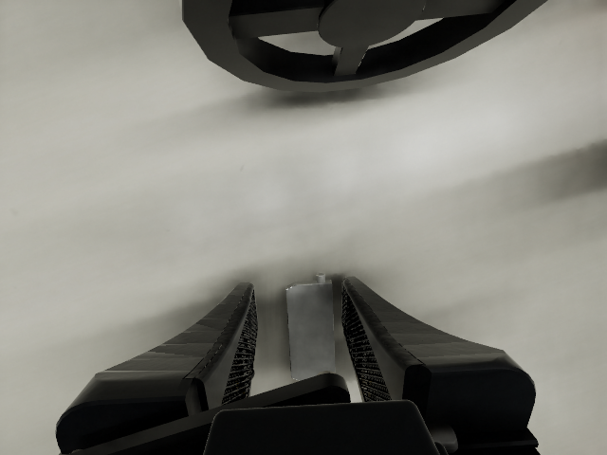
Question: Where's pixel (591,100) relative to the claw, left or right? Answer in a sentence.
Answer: That's right.

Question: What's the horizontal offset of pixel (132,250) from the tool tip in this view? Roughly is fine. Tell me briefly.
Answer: About 3 inches left.

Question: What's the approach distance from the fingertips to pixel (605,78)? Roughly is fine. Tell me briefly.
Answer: Estimated 1 inch.

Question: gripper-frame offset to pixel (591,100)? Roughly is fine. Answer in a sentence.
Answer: It's 5 inches right, 3 inches up and 1 inch forward.

